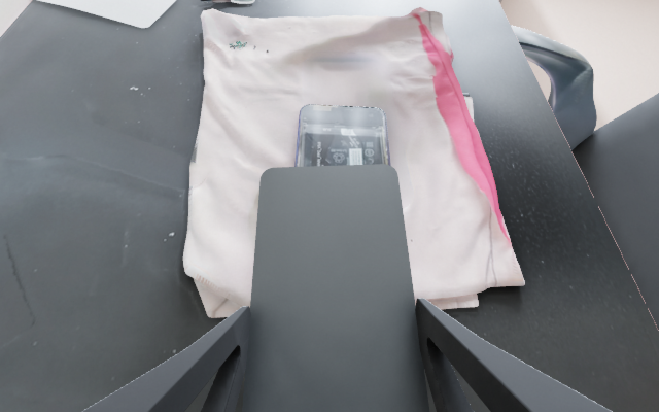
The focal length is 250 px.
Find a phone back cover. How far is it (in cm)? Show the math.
Location: (345, 333)
Edge pixels: (251, 287), (412, 287)
Apparent size = 412 - 251 = 161 px
True size ≈ 7.1 cm
Distance from the camera = focal length * true size / apparent size = 250 * 7.1 / 161 = 11.0 cm
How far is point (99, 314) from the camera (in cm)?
15.7
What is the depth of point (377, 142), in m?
0.21
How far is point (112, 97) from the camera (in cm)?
23.1
